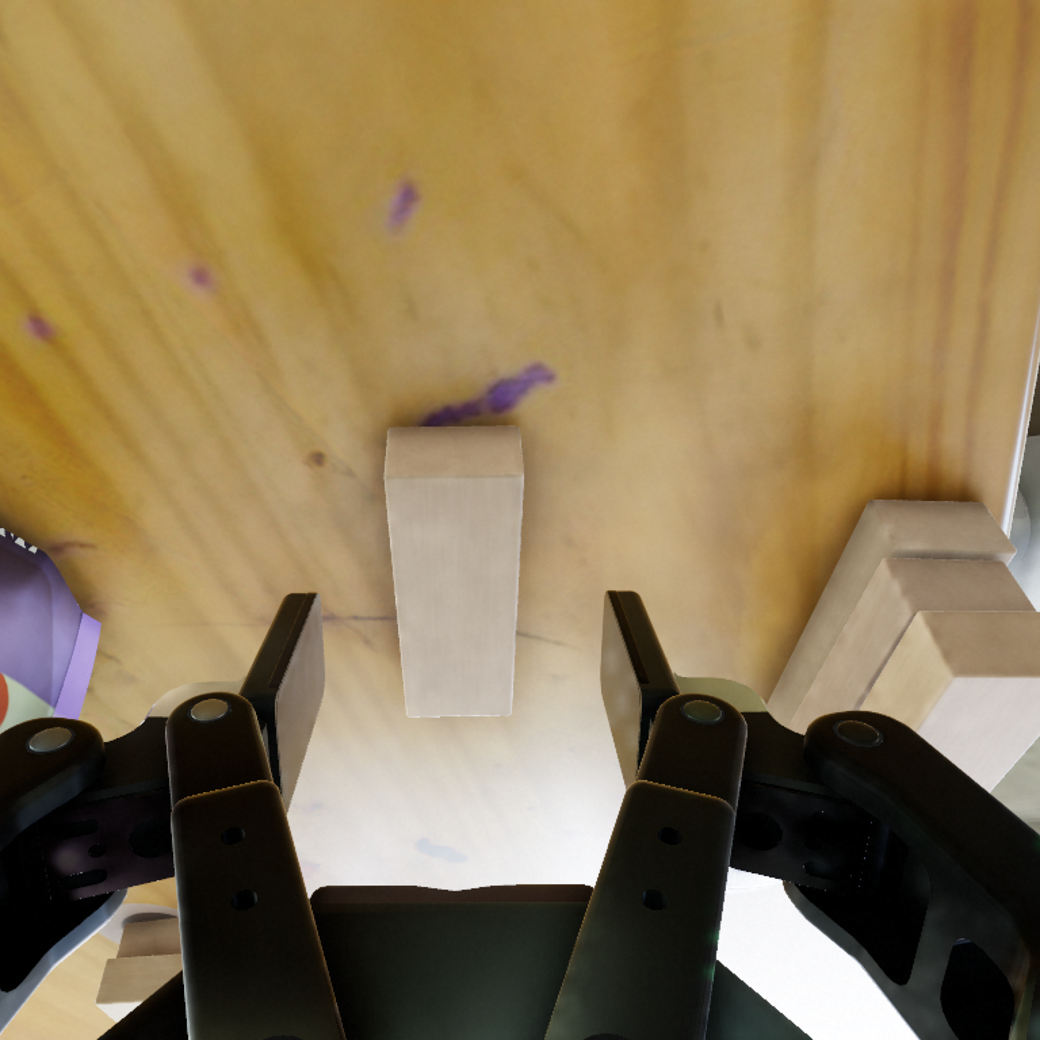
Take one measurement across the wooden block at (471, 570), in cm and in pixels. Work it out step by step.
True size ≈ 2.5 cm
Endpoints: (393, 570), (518, 570)
Apparent size = 518 − 393 = 125 px
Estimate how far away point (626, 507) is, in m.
0.18
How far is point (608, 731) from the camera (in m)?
0.23
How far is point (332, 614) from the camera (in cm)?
19.9
